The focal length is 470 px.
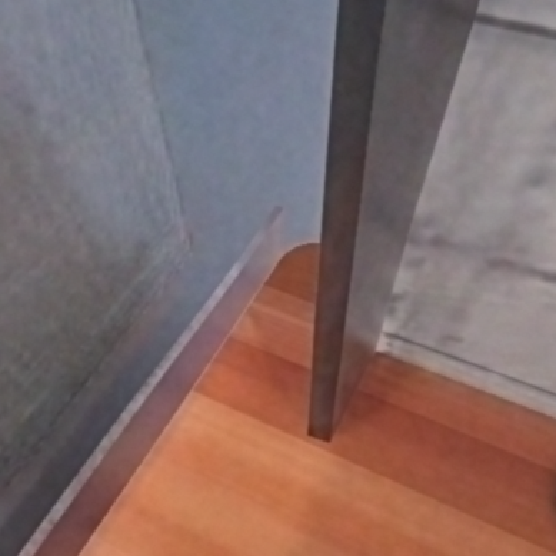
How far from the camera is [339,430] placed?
0.17 meters

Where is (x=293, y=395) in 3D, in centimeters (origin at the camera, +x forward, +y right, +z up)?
(17.6, 0.6, -4.7)

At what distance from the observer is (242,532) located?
0.14 meters

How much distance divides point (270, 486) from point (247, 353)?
55mm

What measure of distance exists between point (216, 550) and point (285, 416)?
52mm

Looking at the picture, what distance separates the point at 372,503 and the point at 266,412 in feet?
0.17

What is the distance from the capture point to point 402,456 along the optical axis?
6.23 inches

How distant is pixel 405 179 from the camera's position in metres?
0.10

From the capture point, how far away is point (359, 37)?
0.07m

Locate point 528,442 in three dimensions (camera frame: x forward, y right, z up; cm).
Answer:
(16.0, 9.1, -6.1)

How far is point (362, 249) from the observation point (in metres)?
0.10

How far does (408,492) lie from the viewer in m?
0.15

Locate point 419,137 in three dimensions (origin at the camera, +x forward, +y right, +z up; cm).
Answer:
(10.0, 2.9, 2.6)

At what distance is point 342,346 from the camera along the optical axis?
121 millimetres

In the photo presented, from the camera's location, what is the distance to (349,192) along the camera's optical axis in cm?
8.9
